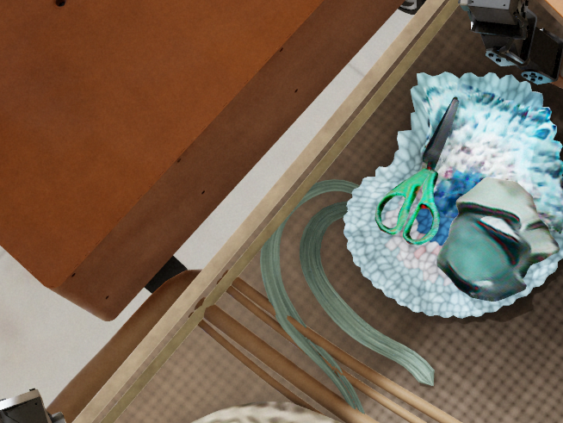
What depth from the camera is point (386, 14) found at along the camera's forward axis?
3.642 ft

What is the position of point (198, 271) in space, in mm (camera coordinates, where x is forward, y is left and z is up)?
(1015, 77, -56)

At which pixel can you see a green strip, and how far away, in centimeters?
(269,256), 94.3 centimeters

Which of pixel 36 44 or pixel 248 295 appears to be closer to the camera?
pixel 248 295

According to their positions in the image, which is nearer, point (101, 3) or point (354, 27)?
point (101, 3)

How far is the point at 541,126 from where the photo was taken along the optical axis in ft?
3.064

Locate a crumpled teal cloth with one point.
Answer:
(501, 235)

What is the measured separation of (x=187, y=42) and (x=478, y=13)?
294mm

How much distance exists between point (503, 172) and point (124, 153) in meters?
0.328

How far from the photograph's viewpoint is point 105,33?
0.993 meters

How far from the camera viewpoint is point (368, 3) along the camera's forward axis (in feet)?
3.465

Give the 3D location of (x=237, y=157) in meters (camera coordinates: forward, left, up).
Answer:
(1.051, 0.042, 0.052)

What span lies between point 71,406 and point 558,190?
0.462 m

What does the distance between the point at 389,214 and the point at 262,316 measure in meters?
0.140

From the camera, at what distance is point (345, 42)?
1075 mm

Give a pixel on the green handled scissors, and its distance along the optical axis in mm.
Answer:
(445, 126), 942 mm

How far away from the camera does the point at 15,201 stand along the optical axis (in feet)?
3.151

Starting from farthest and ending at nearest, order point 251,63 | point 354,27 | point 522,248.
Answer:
1. point 354,27
2. point 251,63
3. point 522,248

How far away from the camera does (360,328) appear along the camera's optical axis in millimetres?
913

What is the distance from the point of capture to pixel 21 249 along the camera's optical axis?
0.947 meters
